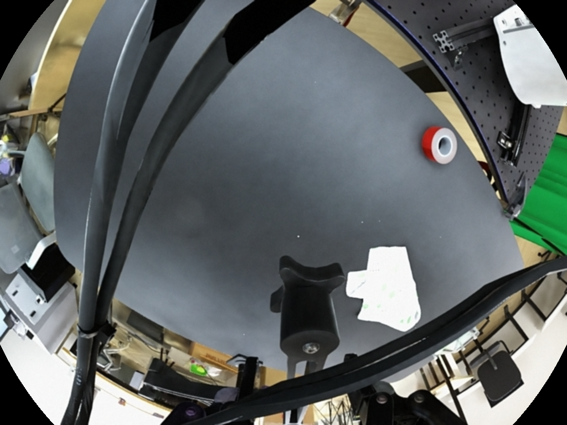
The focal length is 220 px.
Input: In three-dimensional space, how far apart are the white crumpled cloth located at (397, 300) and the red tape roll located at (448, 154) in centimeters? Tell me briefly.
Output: ~27.5 cm
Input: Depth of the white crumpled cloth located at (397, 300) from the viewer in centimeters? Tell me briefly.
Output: Roughly 34.8 cm from the viewpoint.
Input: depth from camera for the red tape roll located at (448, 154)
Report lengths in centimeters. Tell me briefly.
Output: Estimated at 23.5 cm.
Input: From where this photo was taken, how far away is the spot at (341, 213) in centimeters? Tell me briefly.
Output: I'd say 30.1 cm.
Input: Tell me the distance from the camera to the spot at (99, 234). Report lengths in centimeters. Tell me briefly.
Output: 3.0 cm or so.
